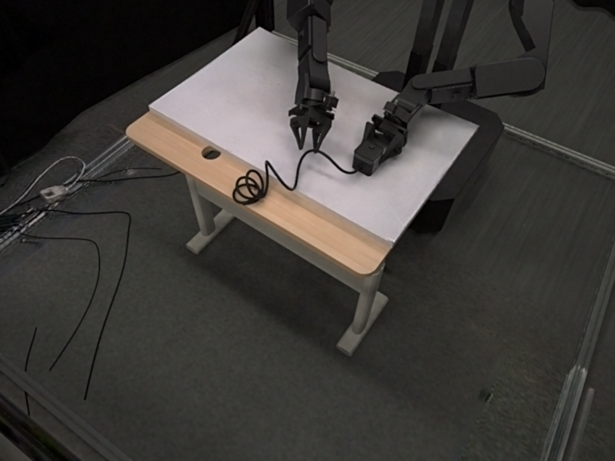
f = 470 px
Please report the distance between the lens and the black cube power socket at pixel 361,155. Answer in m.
Approximately 1.18 metres
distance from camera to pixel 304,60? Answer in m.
Approximately 1.20 metres
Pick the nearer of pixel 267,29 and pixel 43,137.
Pixel 43,137
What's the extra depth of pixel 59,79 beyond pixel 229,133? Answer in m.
Approximately 0.76 metres
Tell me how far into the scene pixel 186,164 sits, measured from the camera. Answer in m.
Approximately 1.25 metres
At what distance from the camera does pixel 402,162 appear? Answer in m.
Approximately 1.24 metres
